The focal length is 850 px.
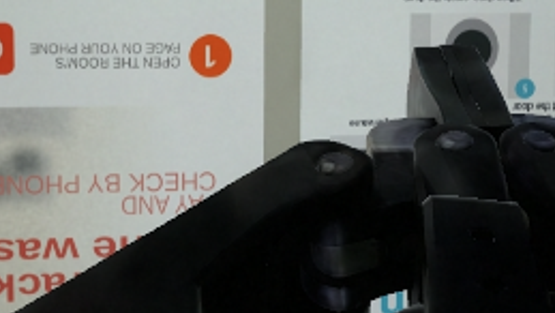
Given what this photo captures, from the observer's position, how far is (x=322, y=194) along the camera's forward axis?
11.3 cm

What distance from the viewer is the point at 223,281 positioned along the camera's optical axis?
101 mm

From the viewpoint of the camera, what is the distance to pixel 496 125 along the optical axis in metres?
0.133

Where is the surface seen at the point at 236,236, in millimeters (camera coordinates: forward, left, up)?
(103, 5, -9)

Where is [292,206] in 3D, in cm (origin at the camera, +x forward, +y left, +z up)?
(10.9, -0.2, -0.6)

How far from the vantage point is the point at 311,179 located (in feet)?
0.381

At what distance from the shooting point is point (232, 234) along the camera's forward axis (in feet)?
0.340

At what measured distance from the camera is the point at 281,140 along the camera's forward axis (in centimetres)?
69.4

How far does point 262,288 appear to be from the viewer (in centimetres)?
10.8

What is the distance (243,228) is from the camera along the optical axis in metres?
0.104

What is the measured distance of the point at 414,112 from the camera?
0.163 meters

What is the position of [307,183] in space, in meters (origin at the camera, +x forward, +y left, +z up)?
(0.115, -0.004, -0.003)
